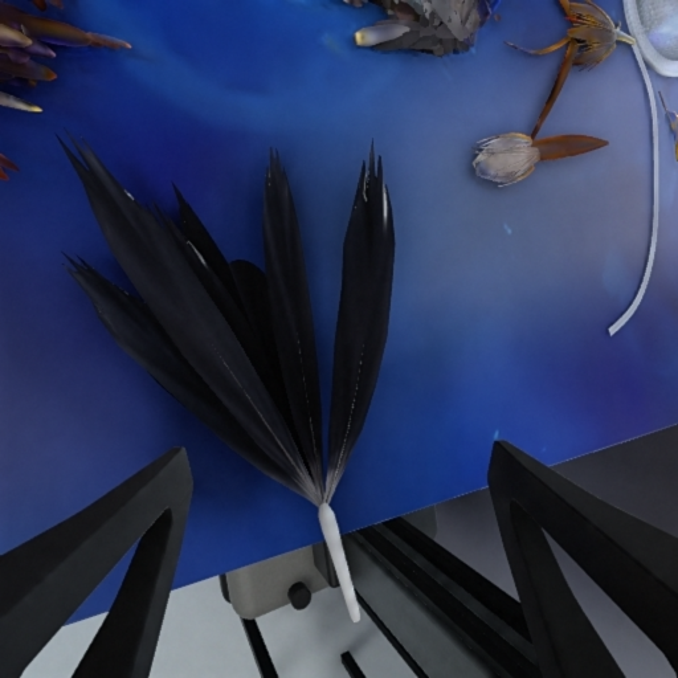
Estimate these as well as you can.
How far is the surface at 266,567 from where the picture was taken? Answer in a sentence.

The distance between the camera and the surface at 266,567 comes out to 0.812 metres.

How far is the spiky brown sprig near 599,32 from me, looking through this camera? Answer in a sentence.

Looking through the camera, the spiky brown sprig near 599,32 is about 0.260 metres away.

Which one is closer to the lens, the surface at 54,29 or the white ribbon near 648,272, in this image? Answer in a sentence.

Comparing the surface at 54,29 and the white ribbon near 648,272, the smaller distance from the camera belongs to the surface at 54,29.

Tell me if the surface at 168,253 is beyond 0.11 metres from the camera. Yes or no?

Yes

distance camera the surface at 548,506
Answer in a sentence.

From the viewpoint of this photo, the surface at 548,506 is 0.084 metres away.

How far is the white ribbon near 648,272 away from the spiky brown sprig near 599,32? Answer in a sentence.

Measured in 3D, the distance from the white ribbon near 648,272 to the spiky brown sprig near 599,32 is 0.154 metres.

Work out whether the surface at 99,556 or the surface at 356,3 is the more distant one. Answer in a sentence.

Of the surface at 99,556 and the surface at 356,3, the one with the larger depth is the surface at 356,3.

